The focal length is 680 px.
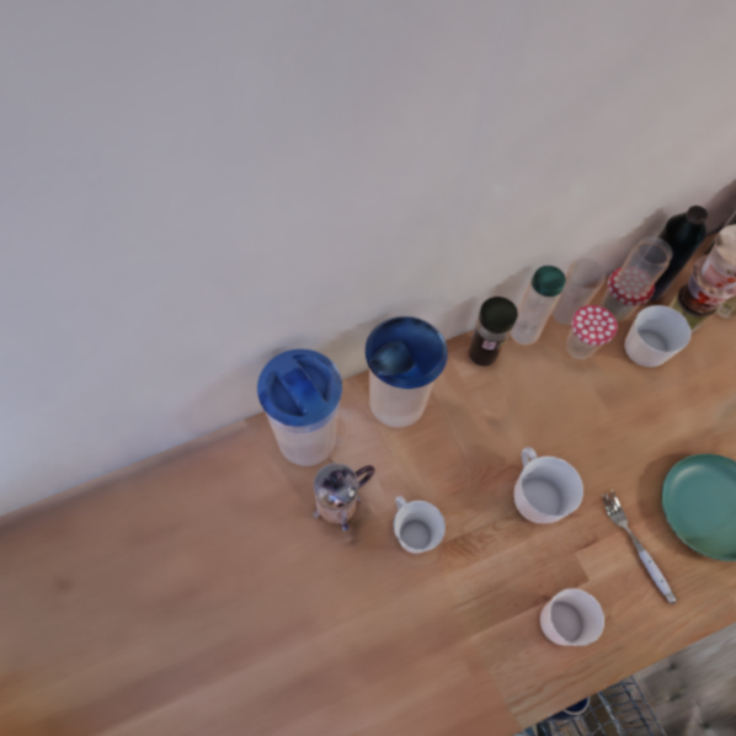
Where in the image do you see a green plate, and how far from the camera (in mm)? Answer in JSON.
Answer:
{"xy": [702, 513], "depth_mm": 1206}

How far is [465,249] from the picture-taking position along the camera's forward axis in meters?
1.083

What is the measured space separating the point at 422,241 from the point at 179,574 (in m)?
0.678

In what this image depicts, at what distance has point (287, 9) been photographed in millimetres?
599

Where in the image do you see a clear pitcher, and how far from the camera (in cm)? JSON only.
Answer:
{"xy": [393, 379], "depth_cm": 107.3}

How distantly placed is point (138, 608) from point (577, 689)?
28.31 inches

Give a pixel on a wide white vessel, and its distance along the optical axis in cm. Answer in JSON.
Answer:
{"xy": [537, 484], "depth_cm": 122.0}

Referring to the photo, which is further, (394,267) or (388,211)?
(394,267)

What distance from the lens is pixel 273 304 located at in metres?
0.980

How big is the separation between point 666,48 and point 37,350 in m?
0.870

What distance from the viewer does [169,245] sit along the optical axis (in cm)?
78.0

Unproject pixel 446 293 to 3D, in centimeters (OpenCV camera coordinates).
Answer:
(13.3, -12.8, 118.4)

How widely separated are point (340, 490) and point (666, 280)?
767 mm

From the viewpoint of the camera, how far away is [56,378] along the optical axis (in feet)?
2.943

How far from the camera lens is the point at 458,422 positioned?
1.274 metres

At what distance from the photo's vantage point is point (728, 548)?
1178 mm

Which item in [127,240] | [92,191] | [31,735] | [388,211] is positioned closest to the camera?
[92,191]

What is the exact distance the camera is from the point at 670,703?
6.232ft

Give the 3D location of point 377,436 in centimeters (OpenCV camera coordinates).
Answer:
(1.6, 12.7, 125.6)

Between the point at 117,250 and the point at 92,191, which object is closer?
the point at 92,191
